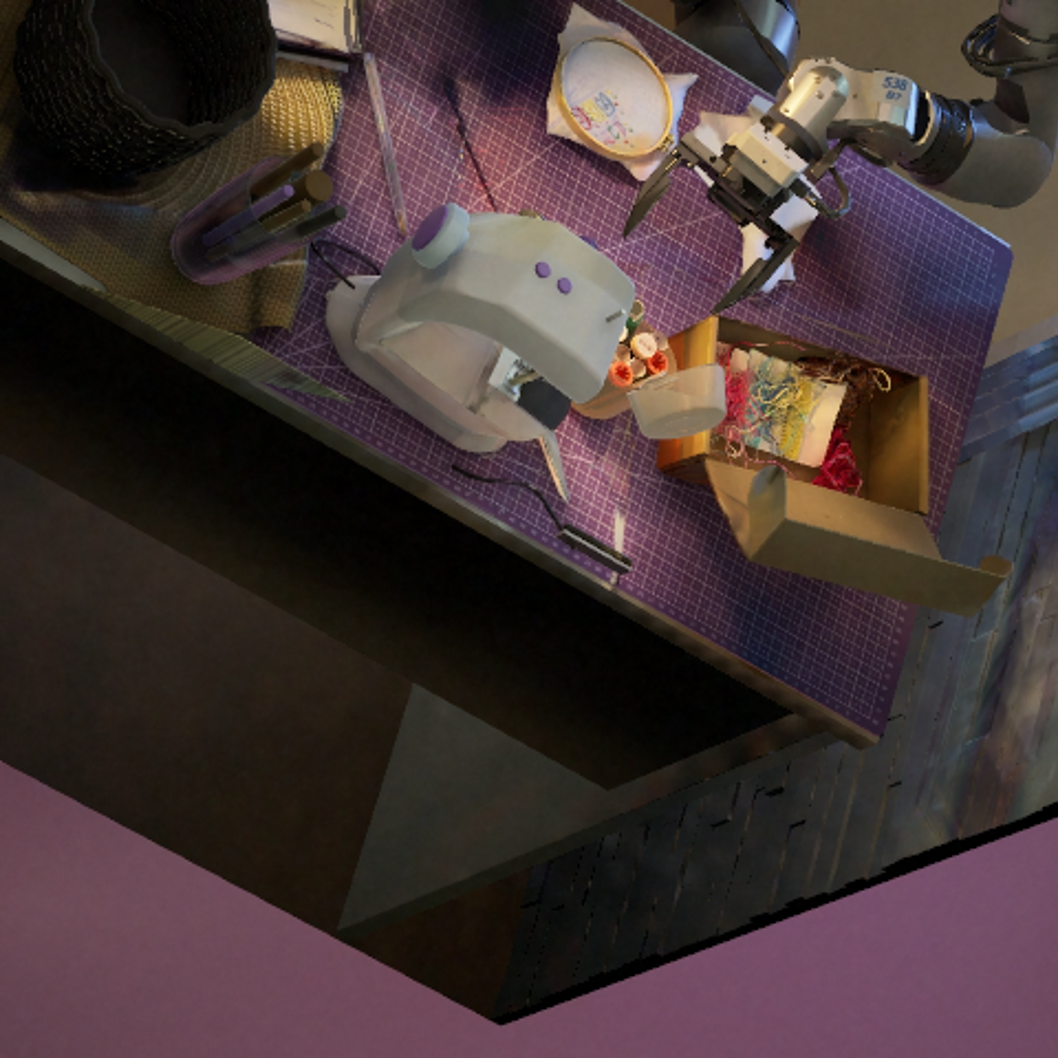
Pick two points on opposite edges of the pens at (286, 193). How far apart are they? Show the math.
True size ≈ 5.6 cm
Edge pixels: (255, 214), (321, 170)
Apparent size = √((321 − 255)² + (214 − 170)²) = 79 px
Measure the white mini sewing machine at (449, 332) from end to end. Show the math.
True size ≈ 22.7 cm
Edge pixels: (343, 361), (632, 283)
Apparent size = √((632 − 343)² + (361 − 283)²) = 299 px
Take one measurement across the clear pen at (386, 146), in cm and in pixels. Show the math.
True size ≈ 14.0 cm
Edge pixels: (368, 53), (404, 235)
Apparent size = √((404 − 368)² + (235 − 53)²) = 186 px
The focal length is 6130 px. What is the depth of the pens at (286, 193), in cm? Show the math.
Depth = focal length × true size / apparent size = 6130 × 5.6 / 79 = 434.5 cm
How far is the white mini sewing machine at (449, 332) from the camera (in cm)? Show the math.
Depth = focal length × true size / apparent size = 6130 × 22.7 / 299 = 465.4 cm
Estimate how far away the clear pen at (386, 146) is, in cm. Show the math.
Depth = focal length × true size / apparent size = 6130 × 14.0 / 186 = 461.4 cm
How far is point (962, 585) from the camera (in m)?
4.538
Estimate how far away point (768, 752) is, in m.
4.720
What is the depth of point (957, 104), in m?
4.598
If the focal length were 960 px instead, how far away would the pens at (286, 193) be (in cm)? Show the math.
Depth = focal length × true size / apparent size = 960 × 5.6 / 79 = 68.1 cm
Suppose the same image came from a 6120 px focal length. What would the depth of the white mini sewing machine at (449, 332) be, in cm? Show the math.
Depth = focal length × true size / apparent size = 6120 × 22.7 / 299 = 464.6 cm
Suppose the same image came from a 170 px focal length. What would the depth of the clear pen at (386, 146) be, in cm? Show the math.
Depth = focal length × true size / apparent size = 170 × 14.0 / 186 = 12.8 cm
